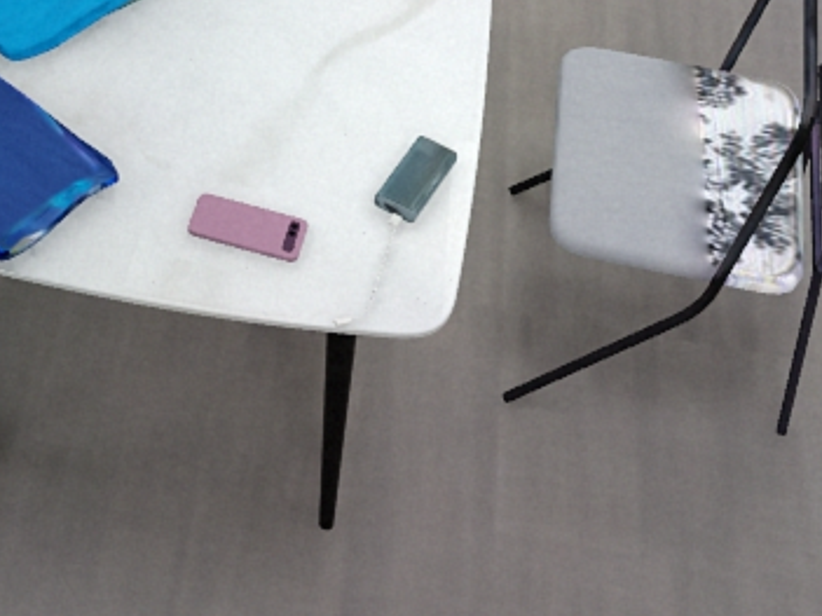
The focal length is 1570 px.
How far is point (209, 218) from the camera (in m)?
2.191
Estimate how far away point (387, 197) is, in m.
2.221
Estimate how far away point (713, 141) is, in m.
2.742
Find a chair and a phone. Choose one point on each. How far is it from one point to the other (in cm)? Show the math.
Chair: pixel (734, 169), depth ≈ 270.1 cm
Phone: pixel (242, 226), depth ≈ 218.7 cm
Offset across the image ≈ 86.6 cm
Depth offset = 270.1 - 218.7 = 51.4 cm
Straight-line distance = √(offset across the image² + depth offset²) = √(86.6² + 51.4²) = 100.7 cm
